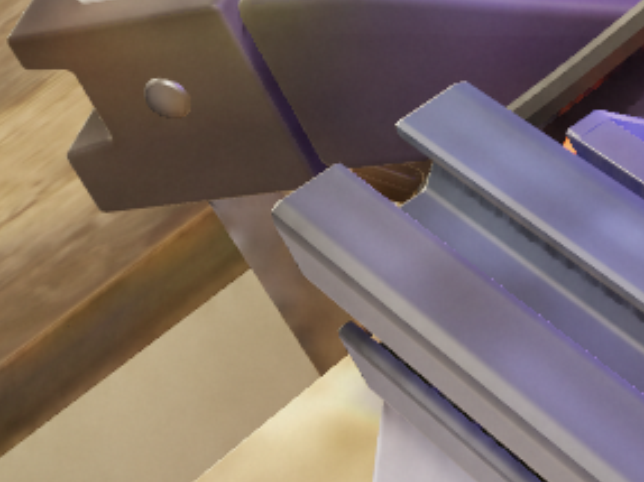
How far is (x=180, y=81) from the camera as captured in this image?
485 mm

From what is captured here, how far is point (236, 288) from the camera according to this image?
1.303 metres

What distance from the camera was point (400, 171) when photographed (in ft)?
2.614

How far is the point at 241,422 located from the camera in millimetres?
1314

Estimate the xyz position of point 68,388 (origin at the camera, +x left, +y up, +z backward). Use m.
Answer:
(0.050, -0.029, -0.849)

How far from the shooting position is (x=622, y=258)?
399 mm

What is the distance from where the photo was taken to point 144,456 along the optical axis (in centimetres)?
130.0

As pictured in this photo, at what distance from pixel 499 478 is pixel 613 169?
0.032m

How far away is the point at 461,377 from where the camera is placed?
0.398 meters

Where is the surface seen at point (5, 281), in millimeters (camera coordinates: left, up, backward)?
(64, -8, -870)

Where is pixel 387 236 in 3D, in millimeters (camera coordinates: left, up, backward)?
(-6, 0, -425)

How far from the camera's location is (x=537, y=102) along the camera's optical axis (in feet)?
1.506

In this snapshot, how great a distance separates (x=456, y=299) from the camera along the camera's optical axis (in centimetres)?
40.8
